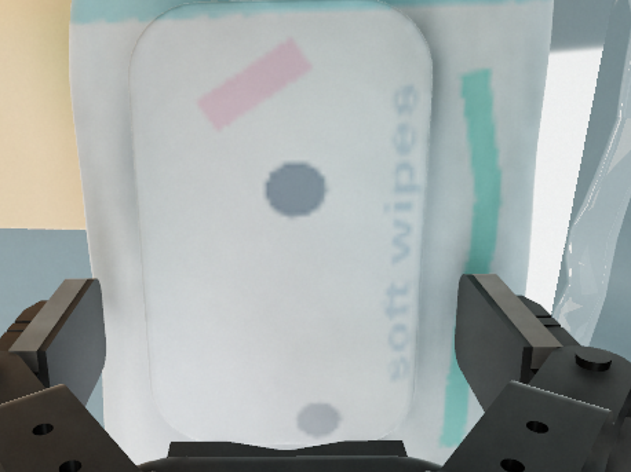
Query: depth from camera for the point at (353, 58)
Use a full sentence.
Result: From where the picture was taken, the point at (353, 58) is about 14 cm away.
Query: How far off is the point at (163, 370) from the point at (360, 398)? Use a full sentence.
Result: The actual distance between the point at (360, 398) and the point at (163, 370) is close to 5 cm.
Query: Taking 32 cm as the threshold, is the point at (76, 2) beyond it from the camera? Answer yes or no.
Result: No.
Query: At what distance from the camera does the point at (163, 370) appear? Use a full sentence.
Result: Relative to the camera, the point at (163, 370) sits at a depth of 16 cm.
